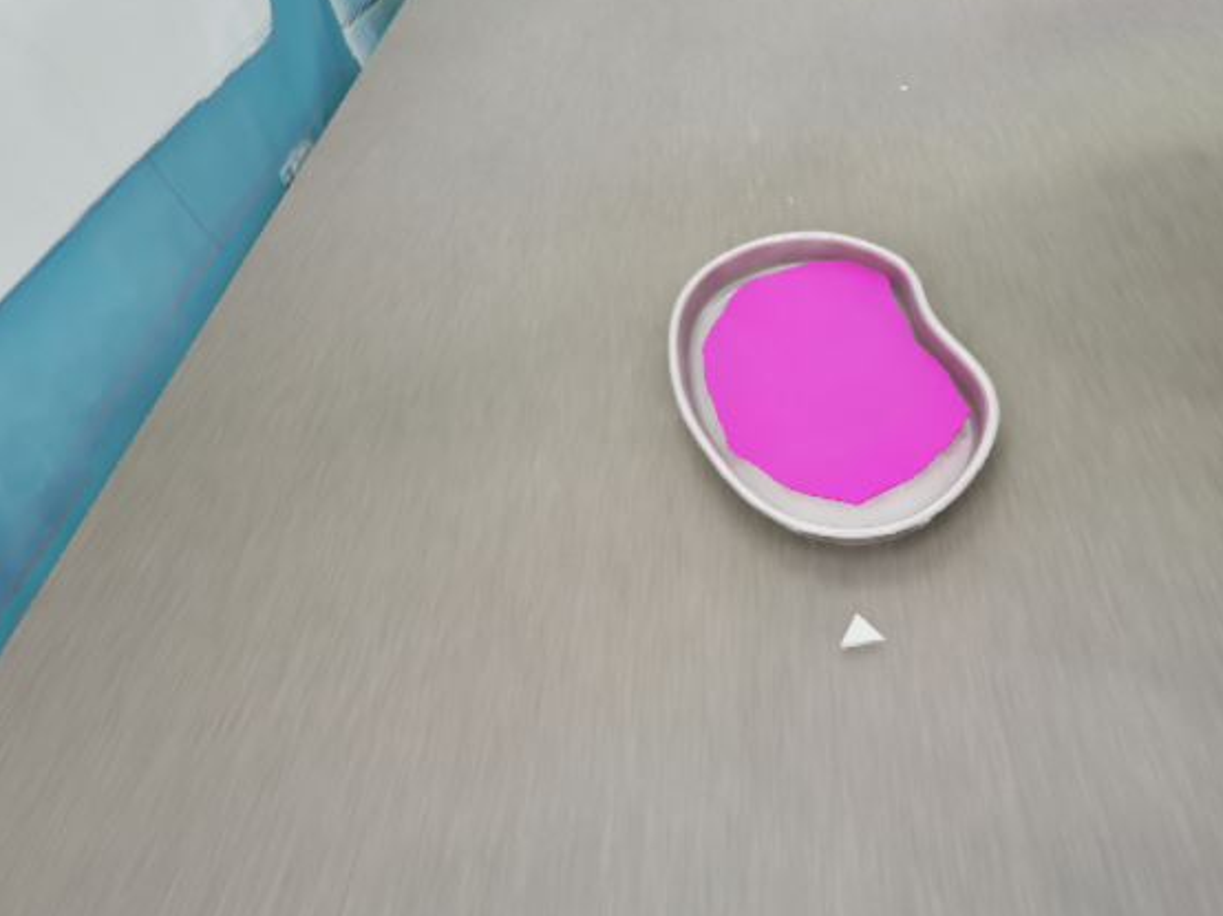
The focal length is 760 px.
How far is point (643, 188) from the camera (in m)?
0.51
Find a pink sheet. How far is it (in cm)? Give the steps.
Position in the image: (881, 405)
Endpoints: (728, 446), (909, 328)
Apparent size = √((909 − 728)² + (446 − 328)²) = 216 px
Actual size ≈ 10.5 cm
Depth = focal length × actual size / apparent size = 760 × 10.5 / 216 = 36.9 cm
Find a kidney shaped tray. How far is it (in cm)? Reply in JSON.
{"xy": [901, 513], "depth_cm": 31.0}
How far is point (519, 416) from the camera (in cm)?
39.4
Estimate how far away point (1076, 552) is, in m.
0.29
